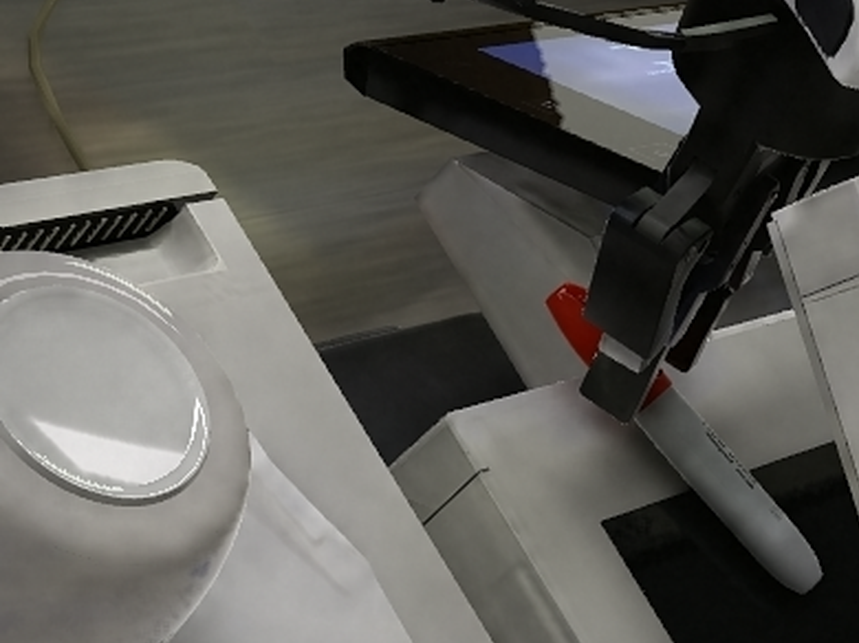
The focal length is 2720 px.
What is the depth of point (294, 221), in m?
2.44
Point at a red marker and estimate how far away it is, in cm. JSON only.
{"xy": [677, 434], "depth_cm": 95.0}
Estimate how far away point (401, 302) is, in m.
2.48
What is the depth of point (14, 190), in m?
0.87
